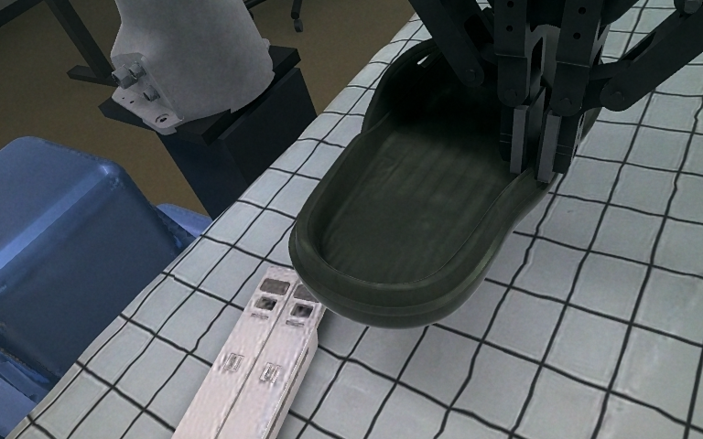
Q1. camera to the point at column 530, row 147 distance pls
[centimeters]
A1. 24.1 centimetres

Q2. Who is nearer to the camera, the point at column 82, row 262 or the point at column 380, row 253?
A2. the point at column 380, row 253

Q3. Tell me the distance between the camera and the point at column 217, row 370. [centimeters]
A3. 34.8 centimetres

Q4. I'd like the distance from the camera to the point at column 528, row 113. [centimeters]
A4. 22.3 centimetres

Q5. The point at column 320, row 247 — depth? [centimeters]
A5. 23.3 centimetres

Q6. what depth is the point at column 270, row 138 at
[centimeters]
A6. 63.2 centimetres

